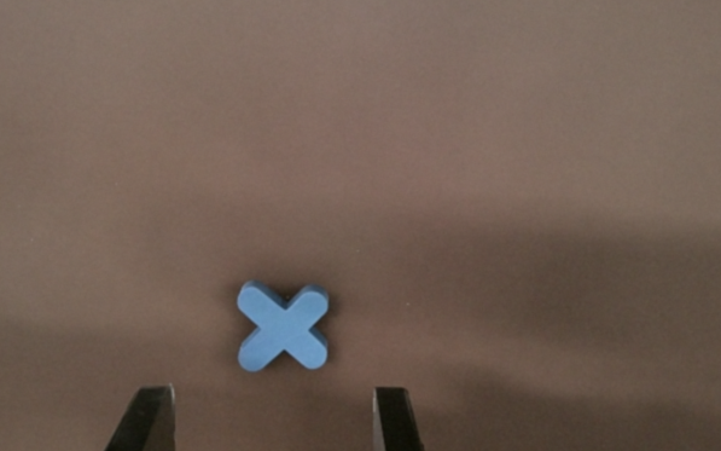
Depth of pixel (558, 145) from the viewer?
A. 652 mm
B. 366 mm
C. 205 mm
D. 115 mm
C
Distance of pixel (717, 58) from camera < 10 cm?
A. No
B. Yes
A
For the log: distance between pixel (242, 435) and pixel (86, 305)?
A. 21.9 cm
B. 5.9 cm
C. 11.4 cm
B
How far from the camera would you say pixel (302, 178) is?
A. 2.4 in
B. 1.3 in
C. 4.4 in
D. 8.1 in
D
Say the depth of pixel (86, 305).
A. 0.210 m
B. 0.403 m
A
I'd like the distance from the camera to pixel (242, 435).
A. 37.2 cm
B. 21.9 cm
B
